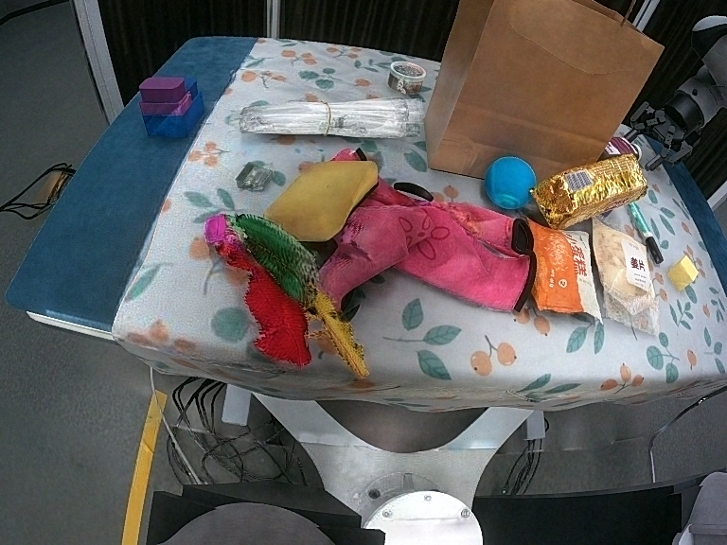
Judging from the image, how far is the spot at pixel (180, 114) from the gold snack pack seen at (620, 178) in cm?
54.4

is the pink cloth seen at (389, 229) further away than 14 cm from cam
Yes

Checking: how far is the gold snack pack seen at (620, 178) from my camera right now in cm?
36.5

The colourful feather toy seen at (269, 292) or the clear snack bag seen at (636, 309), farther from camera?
clear snack bag

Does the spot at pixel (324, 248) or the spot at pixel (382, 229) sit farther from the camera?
spot at pixel (324, 248)

